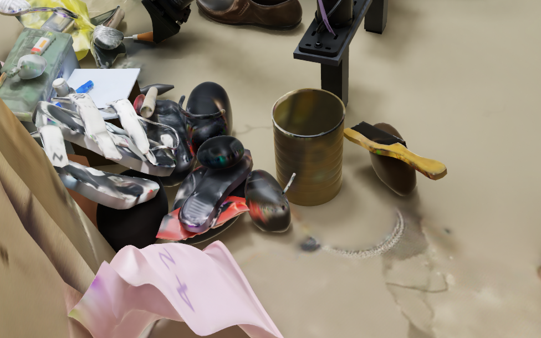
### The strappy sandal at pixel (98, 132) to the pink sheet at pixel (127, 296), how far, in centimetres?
31.8

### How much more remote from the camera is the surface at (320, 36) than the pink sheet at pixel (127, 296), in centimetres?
35.4

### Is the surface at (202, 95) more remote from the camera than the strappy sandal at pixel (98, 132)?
Yes

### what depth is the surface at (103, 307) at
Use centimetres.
75.4

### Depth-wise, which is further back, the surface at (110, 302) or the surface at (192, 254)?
surface at (192, 254)

